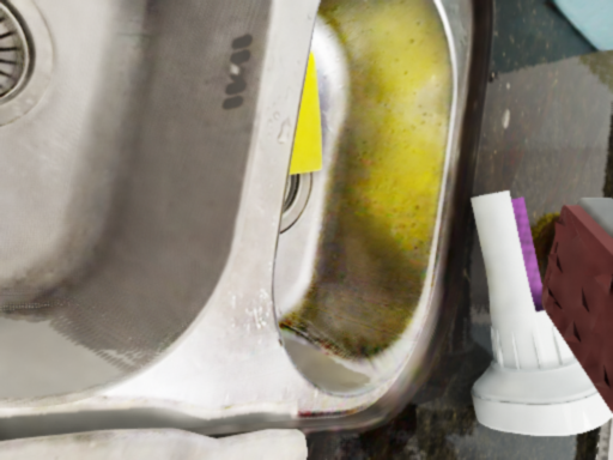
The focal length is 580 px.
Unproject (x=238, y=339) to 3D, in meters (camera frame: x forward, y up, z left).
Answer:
(0.353, -0.067, 0.041)

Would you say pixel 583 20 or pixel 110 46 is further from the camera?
pixel 583 20

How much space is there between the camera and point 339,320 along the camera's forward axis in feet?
1.77

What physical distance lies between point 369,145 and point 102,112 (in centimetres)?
24.8

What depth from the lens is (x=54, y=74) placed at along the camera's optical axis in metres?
0.45

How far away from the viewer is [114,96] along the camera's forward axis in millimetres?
458

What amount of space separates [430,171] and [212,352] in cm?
26.7

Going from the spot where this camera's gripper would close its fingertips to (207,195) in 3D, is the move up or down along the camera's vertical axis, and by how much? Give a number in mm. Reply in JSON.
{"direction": "up", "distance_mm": 26}

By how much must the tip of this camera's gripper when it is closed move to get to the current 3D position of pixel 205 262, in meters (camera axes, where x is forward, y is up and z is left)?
(0.276, -0.017, 0.054)

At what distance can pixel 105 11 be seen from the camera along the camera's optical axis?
1.500 ft

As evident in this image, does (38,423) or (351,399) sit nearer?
(38,423)

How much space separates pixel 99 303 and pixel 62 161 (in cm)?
12.1

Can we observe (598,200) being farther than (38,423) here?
No

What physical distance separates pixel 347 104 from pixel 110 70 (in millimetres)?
237

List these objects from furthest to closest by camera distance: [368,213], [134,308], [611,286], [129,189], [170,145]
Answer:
[368,213] > [129,189] > [170,145] > [134,308] > [611,286]

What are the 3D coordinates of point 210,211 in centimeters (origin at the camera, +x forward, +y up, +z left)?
(37.2, 1.2, 6.2)

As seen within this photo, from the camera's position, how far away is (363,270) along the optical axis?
1.781 ft

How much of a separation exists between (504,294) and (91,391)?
31.9 centimetres

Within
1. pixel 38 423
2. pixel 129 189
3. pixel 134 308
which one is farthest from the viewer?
pixel 129 189

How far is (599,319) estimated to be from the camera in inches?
2.71

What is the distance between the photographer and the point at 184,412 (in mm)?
328

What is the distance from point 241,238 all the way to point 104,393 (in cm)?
11.5

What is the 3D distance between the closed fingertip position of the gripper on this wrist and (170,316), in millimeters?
276

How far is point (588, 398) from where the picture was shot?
16.72 inches

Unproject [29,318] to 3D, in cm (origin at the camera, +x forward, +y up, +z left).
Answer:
(40.4, -6.1, 19.3)

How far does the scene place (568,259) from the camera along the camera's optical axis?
7.8 centimetres

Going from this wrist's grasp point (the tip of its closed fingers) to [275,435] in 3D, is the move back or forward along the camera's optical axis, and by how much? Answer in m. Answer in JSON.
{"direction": "forward", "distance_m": 0.256}
